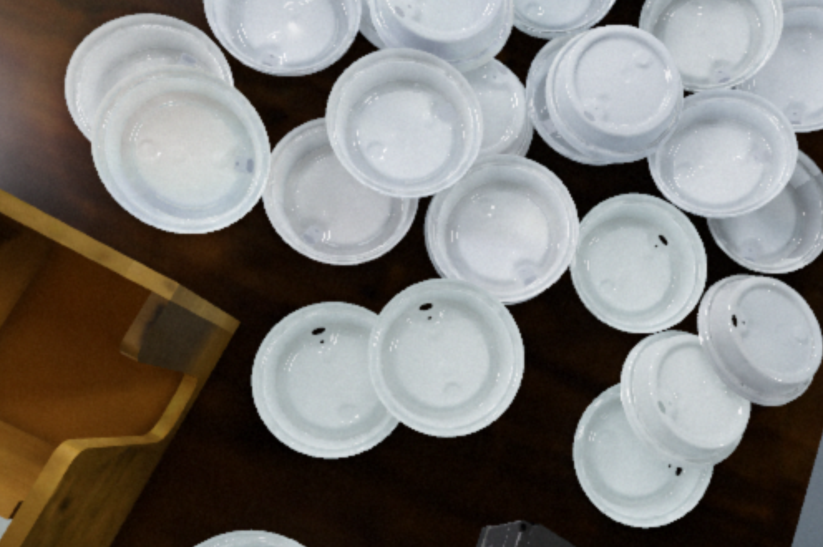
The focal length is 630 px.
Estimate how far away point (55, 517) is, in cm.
27.4
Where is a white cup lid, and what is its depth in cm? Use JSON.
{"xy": [316, 392], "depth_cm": 38.0}
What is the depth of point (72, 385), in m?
0.357
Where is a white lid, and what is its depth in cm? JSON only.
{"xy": [596, 105], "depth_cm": 38.8}
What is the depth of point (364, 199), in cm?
39.6
